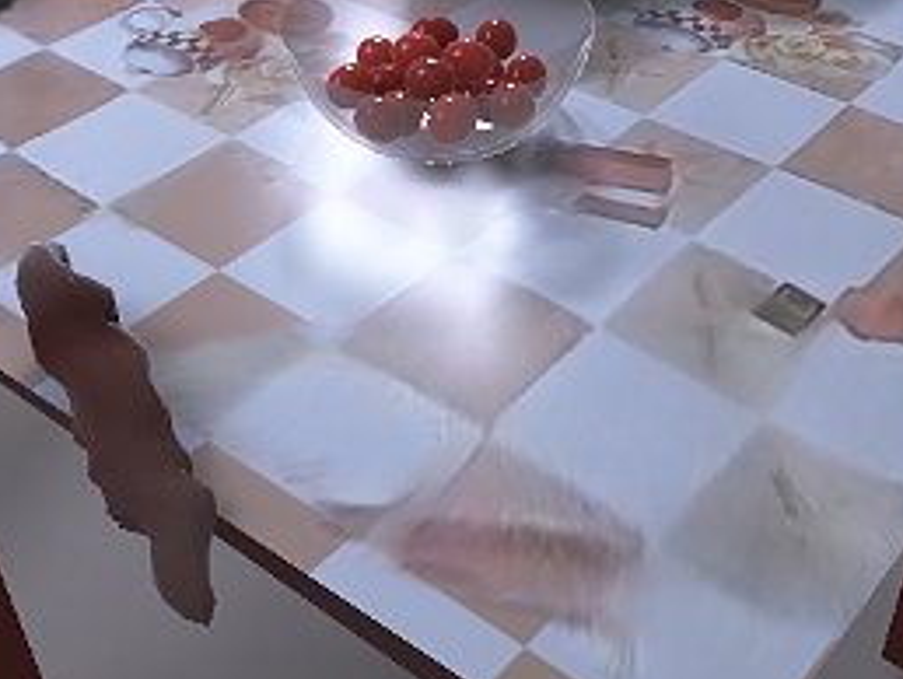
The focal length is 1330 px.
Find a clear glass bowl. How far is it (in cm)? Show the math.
Position in the image: (540, 12)
Edges: (287, 57), (588, 57)
Span in the image = 588 − 287 = 301 px
Real span ≈ 12.8 cm
Distance from the camera = focal length × real span ÷ span in the image = 1330 × 12.8 ÷ 301 = 56.6 cm
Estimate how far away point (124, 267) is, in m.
0.525
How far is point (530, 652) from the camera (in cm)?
38.5
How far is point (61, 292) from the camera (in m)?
0.456
